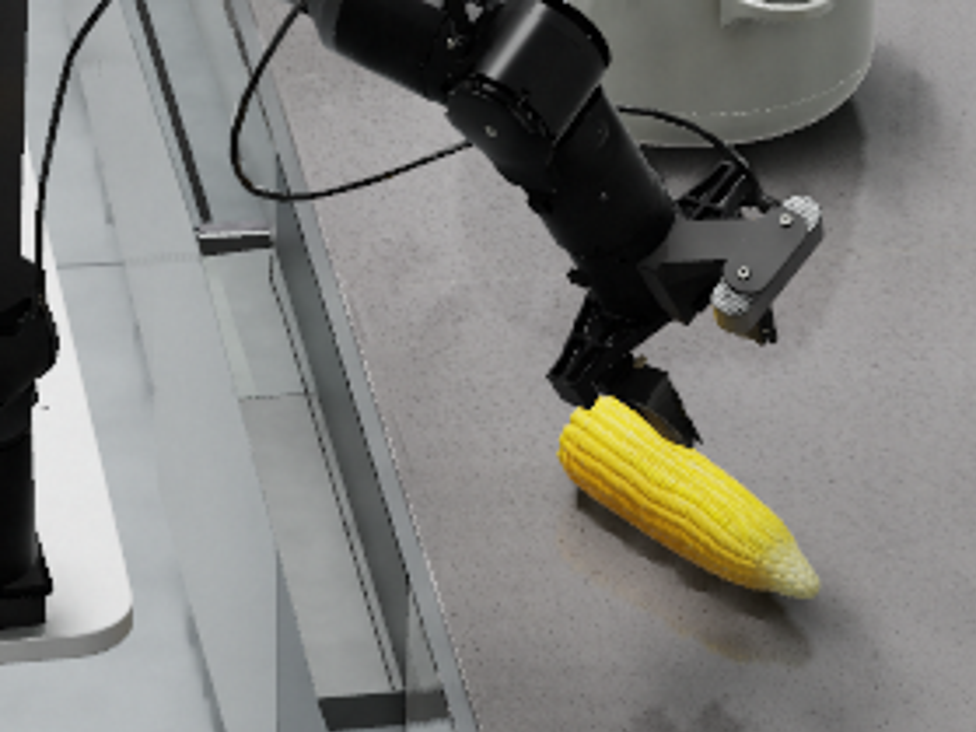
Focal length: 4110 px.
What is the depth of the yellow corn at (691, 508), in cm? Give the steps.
Real span ≈ 4.7 cm
Endpoints: (666, 546), (717, 469)
Span in the image = √((717 − 666)² + (546 − 469)²) = 92 px
Depth = focal length × real span ÷ span in the image = 4110 × 4.7 ÷ 92 = 210.0 cm
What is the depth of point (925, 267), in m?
2.383
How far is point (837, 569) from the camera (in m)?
2.113
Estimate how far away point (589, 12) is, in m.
2.404
